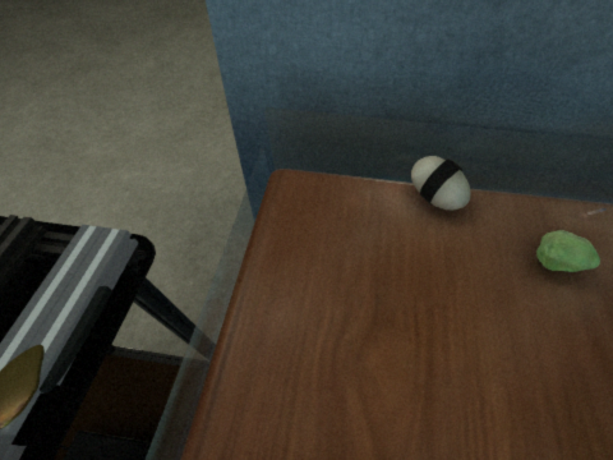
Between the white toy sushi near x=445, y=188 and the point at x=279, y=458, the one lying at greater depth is the white toy sushi near x=445, y=188.
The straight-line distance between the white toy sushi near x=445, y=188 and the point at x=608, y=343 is 155 mm.
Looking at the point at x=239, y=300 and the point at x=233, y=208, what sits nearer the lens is the point at x=239, y=300.
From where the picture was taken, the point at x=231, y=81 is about 325 mm away.
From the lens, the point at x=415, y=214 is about 281 mm away.
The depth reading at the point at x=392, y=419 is 196 mm.
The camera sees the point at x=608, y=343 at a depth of 212 mm.
